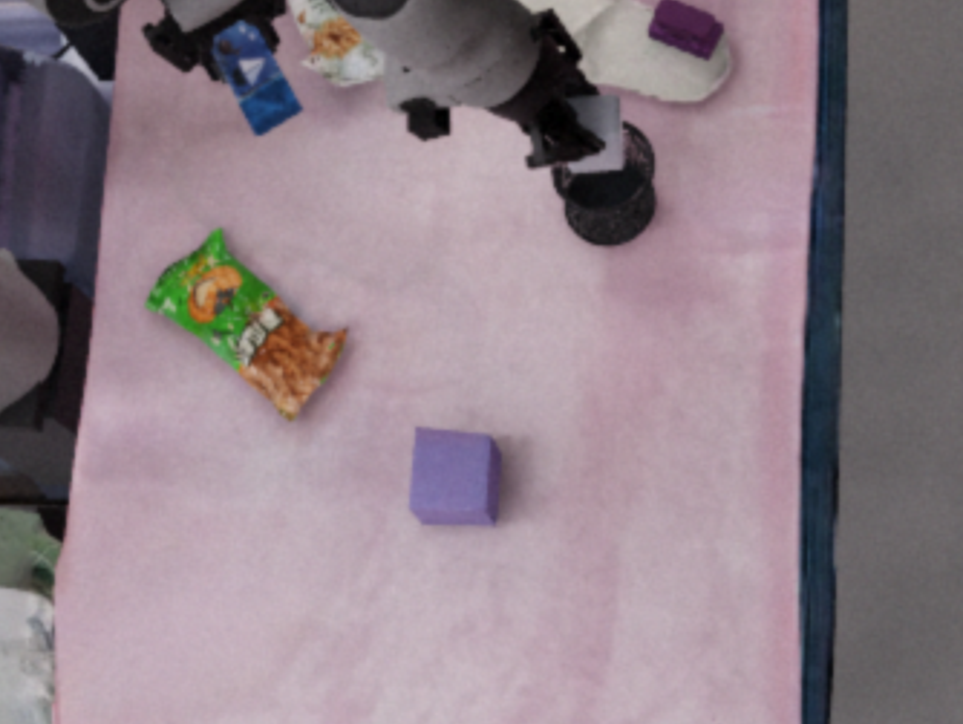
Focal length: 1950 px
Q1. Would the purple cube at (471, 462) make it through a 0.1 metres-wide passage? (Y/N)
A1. Y

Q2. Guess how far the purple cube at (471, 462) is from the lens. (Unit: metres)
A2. Around 1.73 metres

